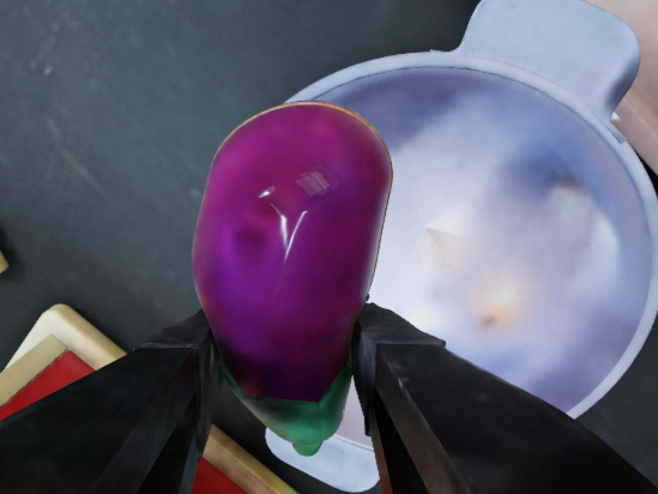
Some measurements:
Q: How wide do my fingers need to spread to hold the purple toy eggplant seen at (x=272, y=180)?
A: 3.3 cm
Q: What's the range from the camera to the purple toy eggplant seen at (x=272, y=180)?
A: 9.1 cm
